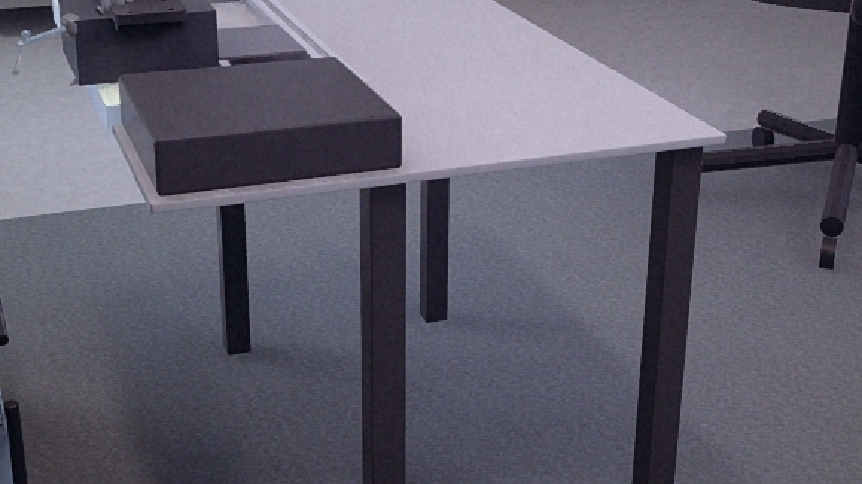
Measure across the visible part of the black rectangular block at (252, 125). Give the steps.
True span ≈ 24.7 cm
Edges: (128, 136), (400, 113)
Apparent span = √((400 - 128)² + (136 - 113)²) = 273 px
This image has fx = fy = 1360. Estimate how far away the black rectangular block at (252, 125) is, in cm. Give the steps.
Distance = focal length · true span / apparent span = 1360 · 24.7 / 273 = 123.0 cm
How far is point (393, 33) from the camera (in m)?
1.660
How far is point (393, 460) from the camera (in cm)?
132.9
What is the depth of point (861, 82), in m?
2.493
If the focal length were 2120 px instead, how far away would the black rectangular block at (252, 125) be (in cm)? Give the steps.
Distance = focal length · true span / apparent span = 2120 · 24.7 / 273 = 191.8 cm
